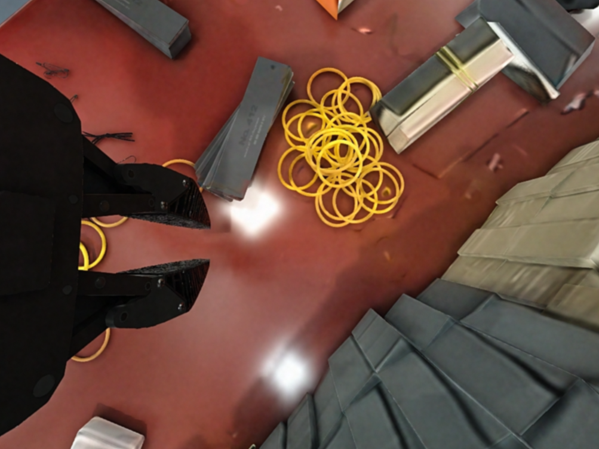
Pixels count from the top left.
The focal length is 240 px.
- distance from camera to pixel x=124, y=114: 250 mm
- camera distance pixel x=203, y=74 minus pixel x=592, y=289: 129 mm
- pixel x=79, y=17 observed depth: 258 mm
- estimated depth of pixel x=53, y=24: 257 mm
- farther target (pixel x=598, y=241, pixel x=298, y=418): pixel x=298, y=418
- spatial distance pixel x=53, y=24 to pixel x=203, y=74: 169 mm
